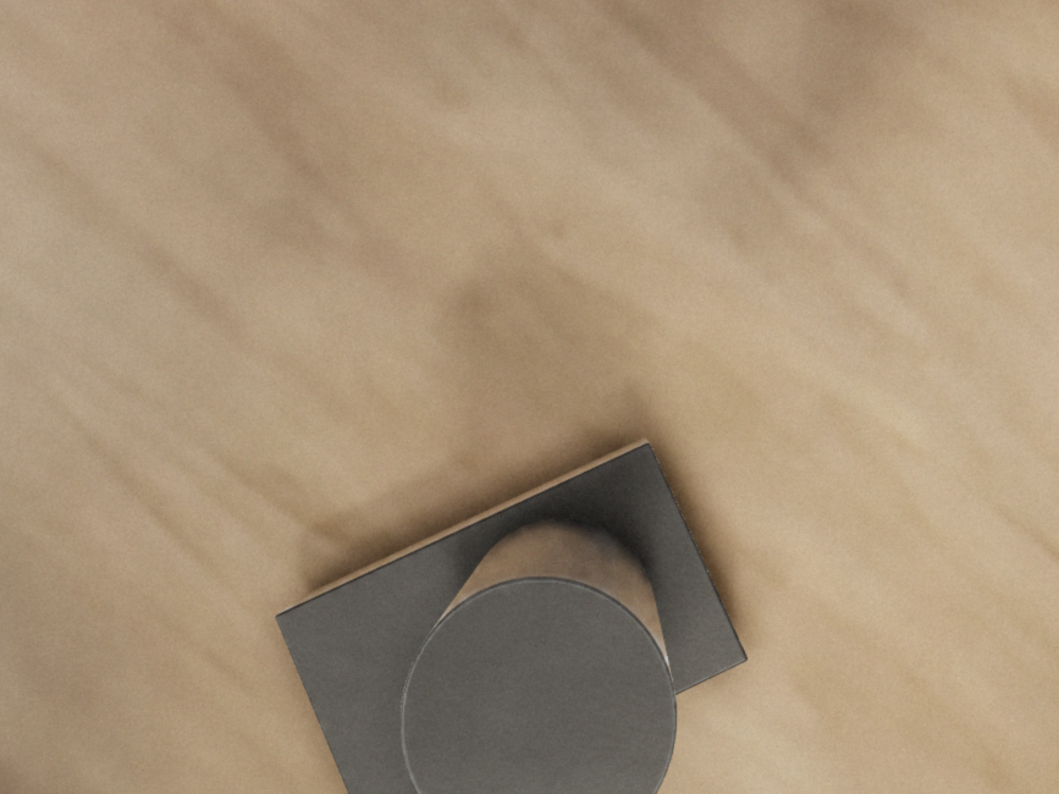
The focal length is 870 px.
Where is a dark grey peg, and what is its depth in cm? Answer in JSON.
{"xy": [566, 676], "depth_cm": 11.3}
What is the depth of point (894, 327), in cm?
18.6
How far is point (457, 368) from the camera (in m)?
0.183
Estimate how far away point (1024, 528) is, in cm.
18.2
